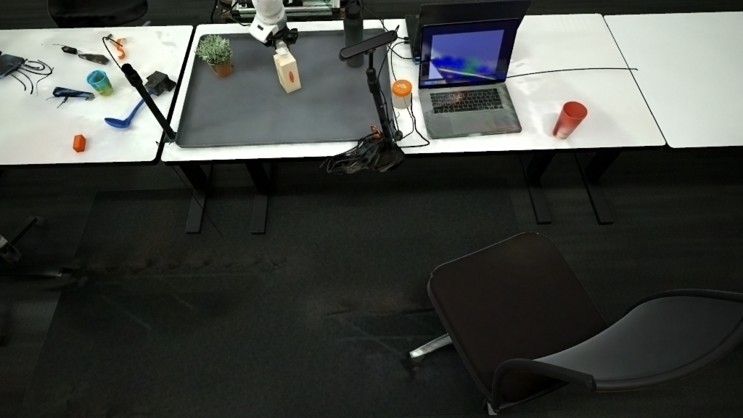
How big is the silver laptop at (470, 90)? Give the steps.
True size ≈ 40.0 cm
Edge pixels: (466, 21), (474, 136)
Apparent size = sqrt((474 - 466)^2 + (136 - 21)^2) = 115 px
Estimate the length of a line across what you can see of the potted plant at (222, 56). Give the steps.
True size ≈ 14.8 cm
Edge pixels: (204, 40), (233, 66)
Apparent size = sqrt((233 - 204)^2 + (66 - 40)^2) = 39 px
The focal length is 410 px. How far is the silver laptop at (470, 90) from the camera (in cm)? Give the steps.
Distance from the camera = focal length * true size / apparent size = 410 * 40.0 / 115 = 142.6 cm
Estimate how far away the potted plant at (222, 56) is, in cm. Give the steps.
Distance from the camera = focal length * true size / apparent size = 410 * 14.8 / 39 = 155.6 cm
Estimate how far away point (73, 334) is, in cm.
191.1
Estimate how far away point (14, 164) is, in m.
1.478
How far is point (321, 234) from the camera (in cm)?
216.3
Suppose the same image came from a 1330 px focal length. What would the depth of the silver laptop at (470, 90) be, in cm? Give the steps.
Distance from the camera = focal length * true size / apparent size = 1330 * 40.0 / 115 = 462.6 cm
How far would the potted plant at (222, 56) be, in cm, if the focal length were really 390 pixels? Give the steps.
Distance from the camera = focal length * true size / apparent size = 390 * 14.8 / 39 = 148.0 cm
